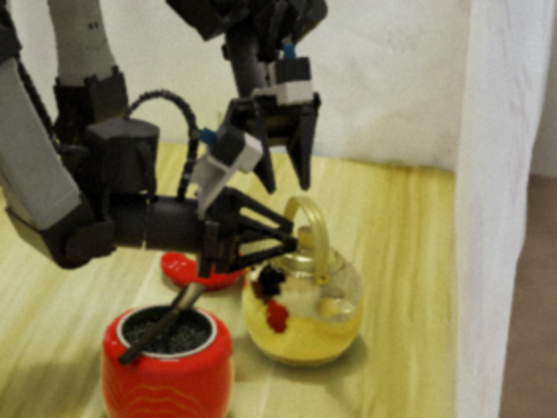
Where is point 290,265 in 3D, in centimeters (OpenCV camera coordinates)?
(1.2, 5.8, 126.6)

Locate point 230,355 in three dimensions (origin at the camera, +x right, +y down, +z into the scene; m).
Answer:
(-0.045, 0.138, 1.159)

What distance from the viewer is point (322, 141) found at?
5.771ft

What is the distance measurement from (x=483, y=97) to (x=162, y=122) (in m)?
0.735

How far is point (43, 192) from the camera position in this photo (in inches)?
44.30

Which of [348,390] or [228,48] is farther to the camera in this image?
[228,48]

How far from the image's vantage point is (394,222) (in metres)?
1.586

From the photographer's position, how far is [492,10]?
1.091m

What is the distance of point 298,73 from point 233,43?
5.71 inches

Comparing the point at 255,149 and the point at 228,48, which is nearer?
the point at 255,149

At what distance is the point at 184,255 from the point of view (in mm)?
1428

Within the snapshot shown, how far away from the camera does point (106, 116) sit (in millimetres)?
1534

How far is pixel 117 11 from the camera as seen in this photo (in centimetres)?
171.3

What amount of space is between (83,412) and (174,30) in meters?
0.673

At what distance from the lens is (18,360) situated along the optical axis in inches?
50.29

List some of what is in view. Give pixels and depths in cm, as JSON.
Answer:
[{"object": "black tea scoop", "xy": [197, 288], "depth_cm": 121.1}, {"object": "gold teapot", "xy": [296, 330], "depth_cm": 125.2}, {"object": "red tea caddy", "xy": [151, 402], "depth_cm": 112.4}]

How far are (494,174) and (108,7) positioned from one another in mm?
811

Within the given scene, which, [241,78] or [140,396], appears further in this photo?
[241,78]
